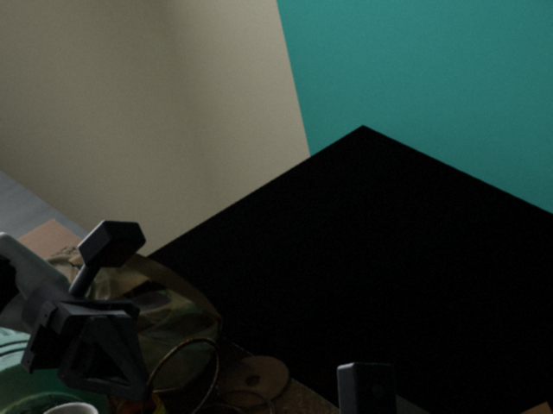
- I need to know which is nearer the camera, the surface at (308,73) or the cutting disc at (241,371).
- The cutting disc at (241,371).
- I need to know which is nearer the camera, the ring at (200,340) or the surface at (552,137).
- The ring at (200,340).
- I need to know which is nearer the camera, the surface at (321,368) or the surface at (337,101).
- The surface at (321,368).
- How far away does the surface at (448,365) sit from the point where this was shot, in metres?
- 1.86 m.
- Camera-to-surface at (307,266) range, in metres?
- 2.10 m.
